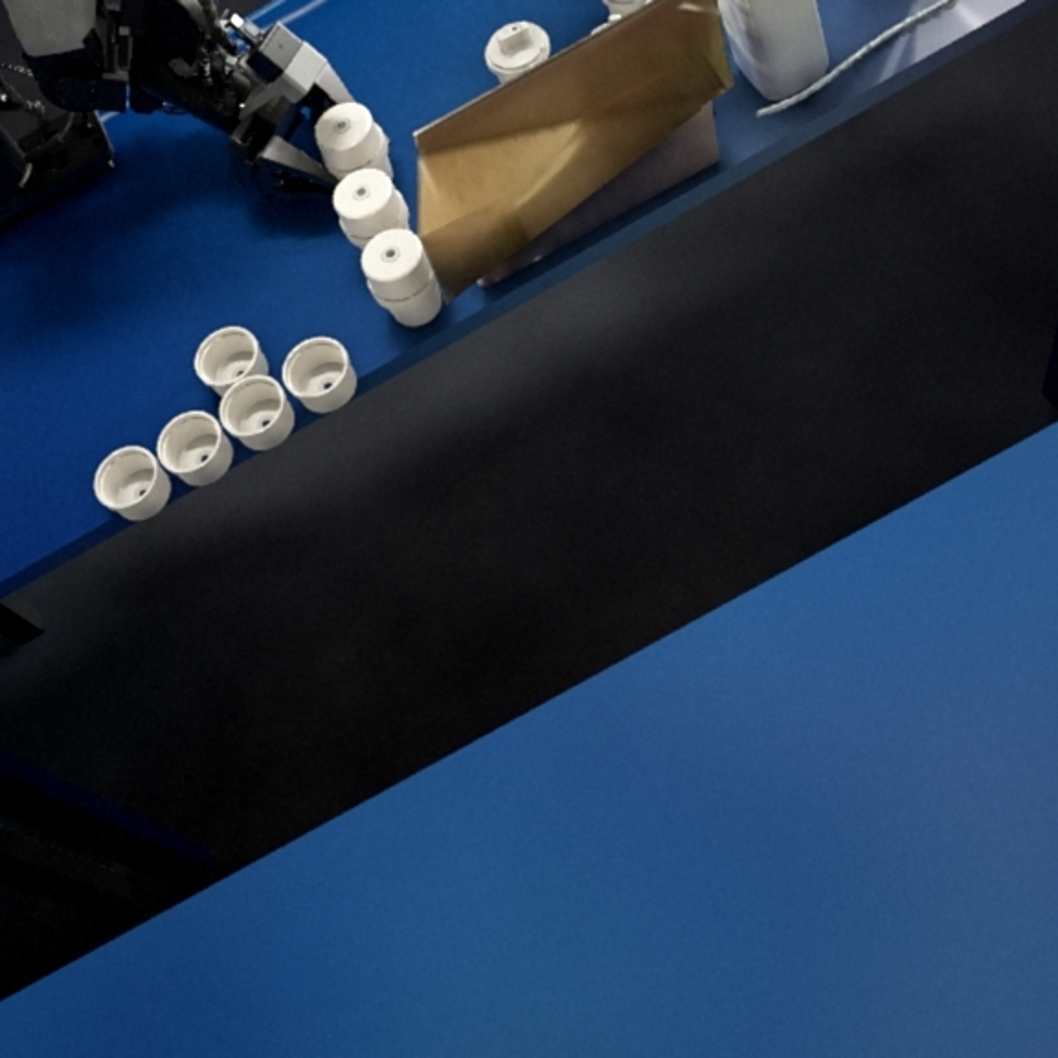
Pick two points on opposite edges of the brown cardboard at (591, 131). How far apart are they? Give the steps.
Physical size: about 24.6 cm
Endpoints: (417, 228), (728, 56)
Apparent size = sqrt((728 - 417)^2 + (228 - 56)^2) = 355 px
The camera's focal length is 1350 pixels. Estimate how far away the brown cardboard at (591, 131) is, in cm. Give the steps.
Depth = focal length * physical size / apparent size = 1350 * 24.6 / 355 = 93.5 cm
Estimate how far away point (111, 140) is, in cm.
118.9
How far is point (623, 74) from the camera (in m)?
0.89
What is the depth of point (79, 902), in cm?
159.9
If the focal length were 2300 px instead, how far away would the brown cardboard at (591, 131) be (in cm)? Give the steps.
Depth = focal length * physical size / apparent size = 2300 * 24.6 / 355 = 159.4 cm
